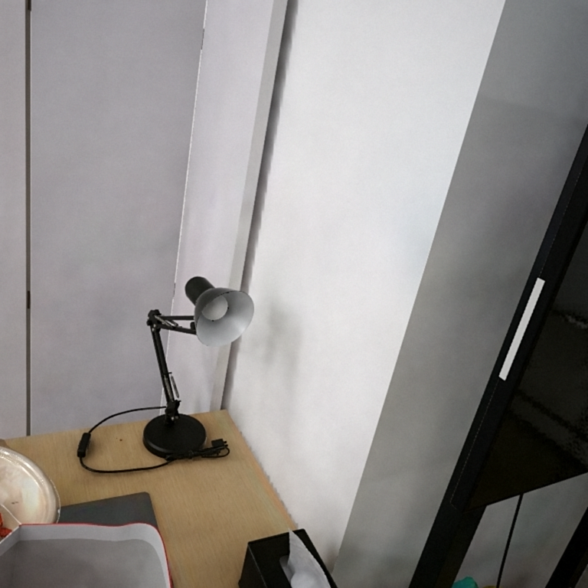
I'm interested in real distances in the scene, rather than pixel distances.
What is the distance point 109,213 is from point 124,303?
0.911 feet

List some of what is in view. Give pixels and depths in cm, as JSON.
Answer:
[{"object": "black power cord", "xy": [85, 436], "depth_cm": 110.8}, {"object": "bundled power cable", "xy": [216, 444], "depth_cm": 117.6}, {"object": "black desk lamp", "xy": [216, 325], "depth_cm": 98.9}]

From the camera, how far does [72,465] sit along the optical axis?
3.478ft

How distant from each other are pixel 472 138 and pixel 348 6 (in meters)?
0.372

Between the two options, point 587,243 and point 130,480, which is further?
point 130,480

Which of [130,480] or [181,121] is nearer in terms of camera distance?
[130,480]

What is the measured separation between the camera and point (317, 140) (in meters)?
0.944

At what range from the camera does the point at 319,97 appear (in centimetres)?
93.5

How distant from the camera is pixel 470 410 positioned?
35.74 inches

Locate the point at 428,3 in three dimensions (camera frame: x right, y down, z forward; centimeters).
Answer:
(18.2, -39.4, 69.3)

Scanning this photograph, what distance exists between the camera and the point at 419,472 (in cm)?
91.7

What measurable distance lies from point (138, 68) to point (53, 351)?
0.797 metres

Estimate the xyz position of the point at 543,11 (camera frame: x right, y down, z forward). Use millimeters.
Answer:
(301, -341, 618)

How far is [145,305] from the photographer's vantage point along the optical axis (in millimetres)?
1550

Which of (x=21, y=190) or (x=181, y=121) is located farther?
(x=181, y=121)

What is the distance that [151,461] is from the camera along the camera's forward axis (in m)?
1.114

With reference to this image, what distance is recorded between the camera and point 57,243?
1328 mm

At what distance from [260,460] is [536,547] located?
757 millimetres
